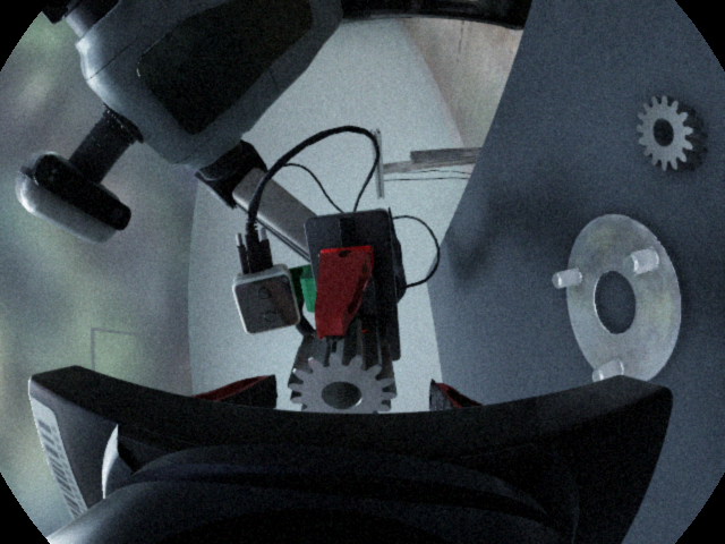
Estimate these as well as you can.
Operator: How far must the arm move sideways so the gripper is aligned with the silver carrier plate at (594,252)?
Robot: 7.7 in right, approximately.
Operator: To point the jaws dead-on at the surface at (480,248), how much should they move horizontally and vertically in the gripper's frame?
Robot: You'd move 8.6 in right and 4.9 in up.
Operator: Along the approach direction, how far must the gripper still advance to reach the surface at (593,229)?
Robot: Looks like 2.3 in.
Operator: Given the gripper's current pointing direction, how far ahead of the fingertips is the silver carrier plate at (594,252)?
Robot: About 2.5 in.
